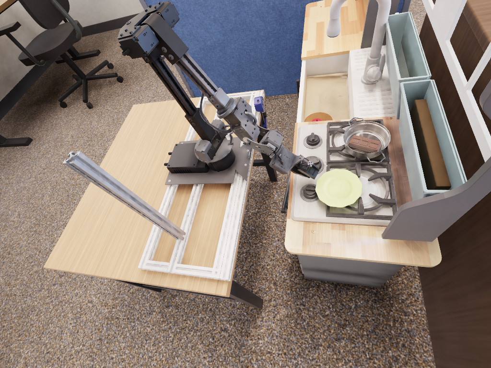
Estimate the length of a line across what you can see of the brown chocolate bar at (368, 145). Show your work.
Real size: about 6.6 cm
Opposite edges: (350, 140), (379, 148)
Size in pixels = sqrt((379 - 350)^2 + (148 - 140)^2) = 30 px
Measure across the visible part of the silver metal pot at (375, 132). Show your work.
Real size: about 9.7 cm
Opposite edges: (344, 132), (386, 146)
Size in pixels = sqrt((386 - 344)^2 + (146 - 132)^2) = 44 px
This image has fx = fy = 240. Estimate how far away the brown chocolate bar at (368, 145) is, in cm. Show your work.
Depth = focal length * real size / size in pixels = 240 * 6.6 / 30 = 52.8 cm
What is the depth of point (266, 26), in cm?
120.6
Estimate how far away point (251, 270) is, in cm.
105.4
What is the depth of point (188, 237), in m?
0.612
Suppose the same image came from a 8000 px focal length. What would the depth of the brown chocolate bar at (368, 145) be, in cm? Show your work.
Depth = focal length * real size / size in pixels = 8000 * 6.6 / 30 = 1760.0 cm
